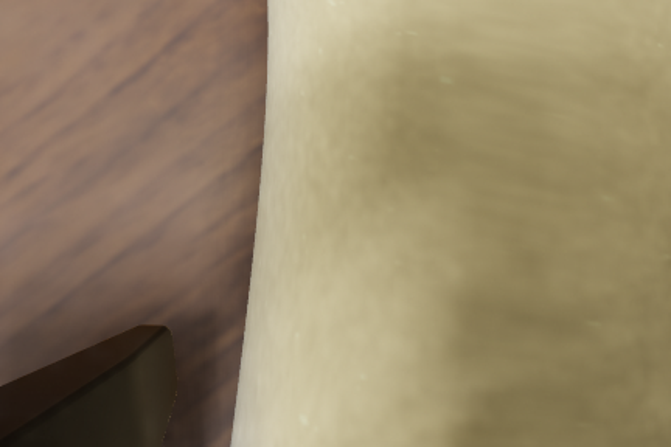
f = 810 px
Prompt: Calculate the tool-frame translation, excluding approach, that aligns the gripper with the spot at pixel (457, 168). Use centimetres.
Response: left: 0.6 centimetres, up: 2.5 centimetres

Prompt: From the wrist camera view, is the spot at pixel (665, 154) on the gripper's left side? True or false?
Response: false

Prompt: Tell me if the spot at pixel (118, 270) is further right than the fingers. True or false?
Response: false

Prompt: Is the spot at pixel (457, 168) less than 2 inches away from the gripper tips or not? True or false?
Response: true

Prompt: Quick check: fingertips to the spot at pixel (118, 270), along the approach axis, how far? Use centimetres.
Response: 2.1 centimetres

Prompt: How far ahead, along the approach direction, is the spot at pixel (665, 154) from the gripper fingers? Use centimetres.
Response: 1.1 centimetres

